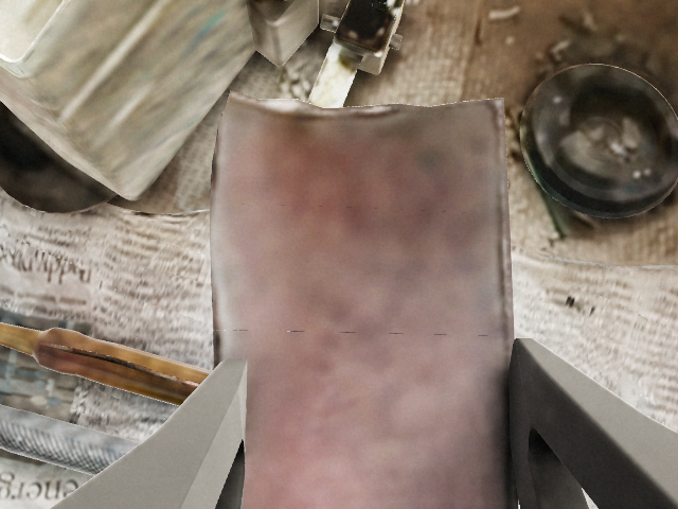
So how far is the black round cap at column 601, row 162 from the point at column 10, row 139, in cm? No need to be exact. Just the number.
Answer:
20
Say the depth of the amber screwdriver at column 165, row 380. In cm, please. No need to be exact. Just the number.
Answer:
23
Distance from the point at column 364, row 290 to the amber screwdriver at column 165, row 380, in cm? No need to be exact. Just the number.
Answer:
13
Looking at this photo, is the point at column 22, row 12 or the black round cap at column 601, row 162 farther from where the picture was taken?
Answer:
black round cap at column 601, row 162
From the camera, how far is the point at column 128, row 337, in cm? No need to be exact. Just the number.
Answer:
25
